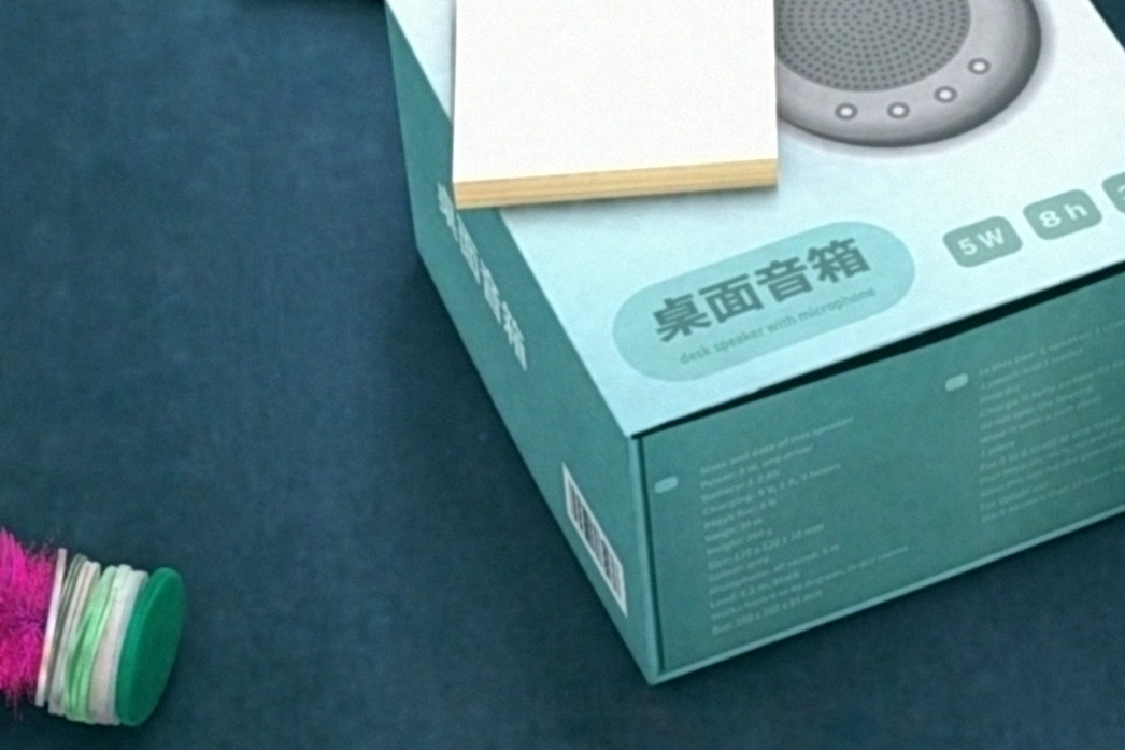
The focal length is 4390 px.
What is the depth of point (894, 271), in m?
1.036
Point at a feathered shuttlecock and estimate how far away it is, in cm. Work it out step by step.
Position in the image: (99, 669)
Opposite edges: (84, 720), (92, 562)
Size in the image = sqrt((92 - 84)^2 + (720 - 562)^2) = 158 px
Physical size: about 3.8 cm
Distance from the camera = focal length * physical size / size in the image = 4390 * 3.8 / 158 = 105.6 cm
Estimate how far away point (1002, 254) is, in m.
1.038
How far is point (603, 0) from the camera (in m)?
1.089
